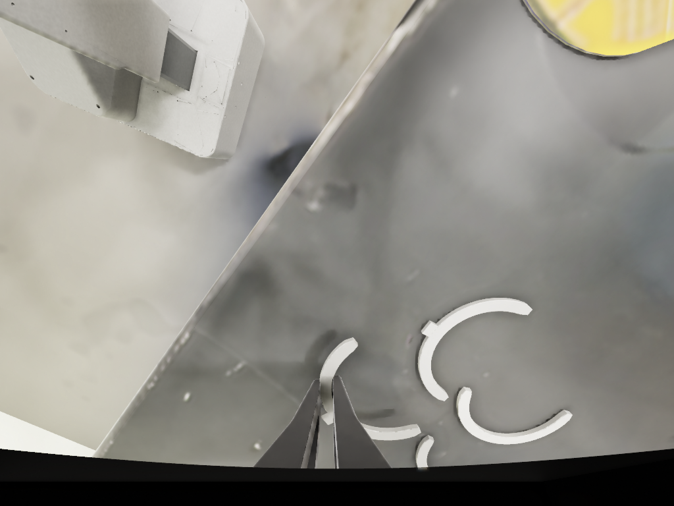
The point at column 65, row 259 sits 50.5 in from the camera.
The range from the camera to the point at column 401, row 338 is 5.1 in.
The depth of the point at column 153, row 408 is 5.7 in.
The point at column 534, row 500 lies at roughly 0.7 in from the camera.
